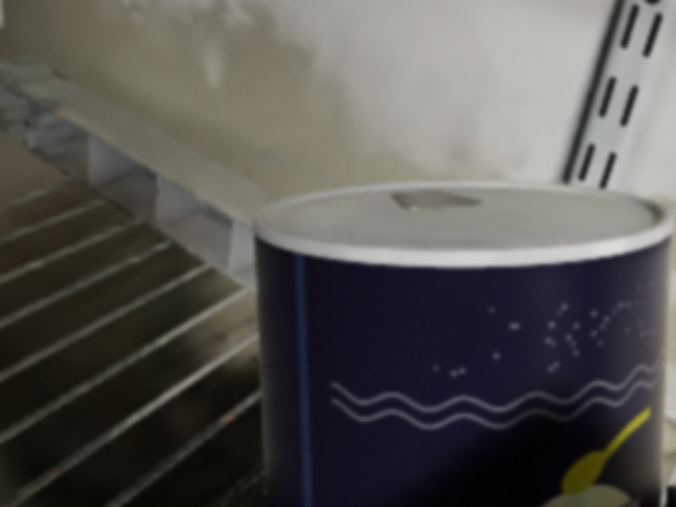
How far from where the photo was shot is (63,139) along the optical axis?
0.51 metres

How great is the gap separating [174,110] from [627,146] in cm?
28.2

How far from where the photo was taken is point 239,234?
1.356ft

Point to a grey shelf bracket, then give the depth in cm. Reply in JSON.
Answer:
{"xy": [208, 196], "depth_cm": 41.8}

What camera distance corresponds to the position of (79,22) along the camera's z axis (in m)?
0.56

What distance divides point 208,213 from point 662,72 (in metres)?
0.24

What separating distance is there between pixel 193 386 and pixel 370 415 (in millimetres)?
491

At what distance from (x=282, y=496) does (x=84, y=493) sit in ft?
2.09

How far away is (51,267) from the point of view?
0.67 meters

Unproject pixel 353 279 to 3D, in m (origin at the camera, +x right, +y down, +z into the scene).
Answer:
(0.003, 0.004, 0.147)

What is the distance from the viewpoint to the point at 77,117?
1.536 ft

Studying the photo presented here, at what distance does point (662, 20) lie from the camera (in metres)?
0.34

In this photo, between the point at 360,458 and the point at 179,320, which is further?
the point at 179,320

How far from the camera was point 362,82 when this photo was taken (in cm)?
45.3

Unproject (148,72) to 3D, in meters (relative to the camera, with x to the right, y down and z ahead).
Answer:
(-0.110, -0.108, 0.539)

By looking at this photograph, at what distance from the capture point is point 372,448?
0.15 m
